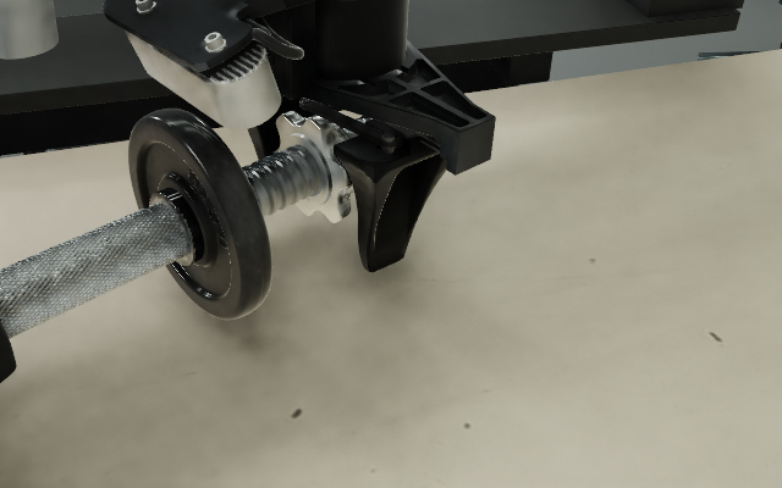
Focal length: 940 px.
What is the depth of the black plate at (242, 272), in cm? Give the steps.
Actual size ≈ 8.9 cm
Edge pixels: (154, 112), (250, 313)
Apparent size = sqrt((250 - 154)^2 + (313 - 112)^2) = 223 px
Distance = focal length * actual size / apparent size = 940 * 8.9 / 223 = 37.5 cm
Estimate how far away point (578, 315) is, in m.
0.425
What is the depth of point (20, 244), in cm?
45.9
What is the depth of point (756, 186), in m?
0.512
